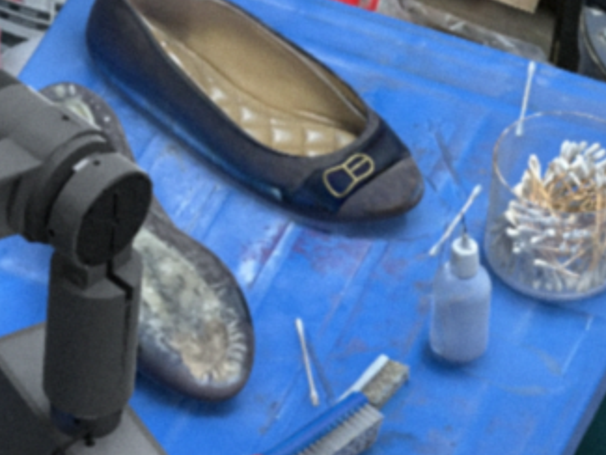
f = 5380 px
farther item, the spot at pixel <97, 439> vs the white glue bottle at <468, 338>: the white glue bottle at <468, 338>
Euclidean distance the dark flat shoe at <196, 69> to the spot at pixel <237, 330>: 0.3 meters
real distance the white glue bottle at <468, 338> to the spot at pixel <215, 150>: 0.2 meters
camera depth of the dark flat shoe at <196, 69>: 3.3 meters
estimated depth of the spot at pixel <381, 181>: 3.2 meters
